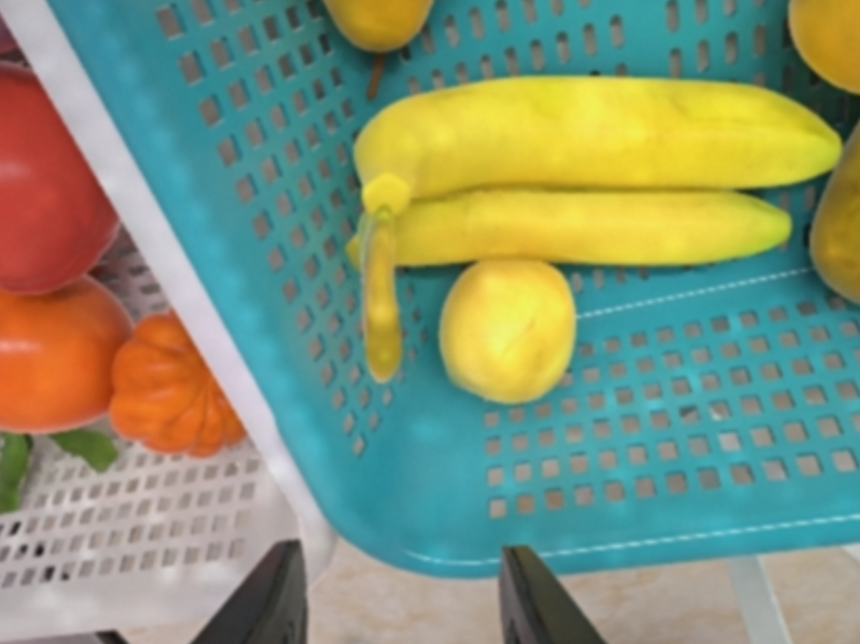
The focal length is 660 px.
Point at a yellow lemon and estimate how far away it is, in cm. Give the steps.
Location: (507, 346)
Edge pixels: (507, 258), (507, 404)
Apparent span = 404 - 258 = 146 px
Real span ≈ 5.4 cm
Depth = focal length * real span / apparent span = 660 * 5.4 / 146 = 24.4 cm
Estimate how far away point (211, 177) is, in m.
0.17
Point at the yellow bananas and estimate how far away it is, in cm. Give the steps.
Location: (661, 188)
Edge pixels: (346, 256), (796, 101)
Apparent span = sqrt((796 - 346)^2 + (256 - 101)^2) = 476 px
Real span ≈ 15.2 cm
Depth = focal length * real span / apparent span = 660 * 15.2 / 476 = 21.1 cm
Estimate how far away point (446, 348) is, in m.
0.24
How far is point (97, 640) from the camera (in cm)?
56.8
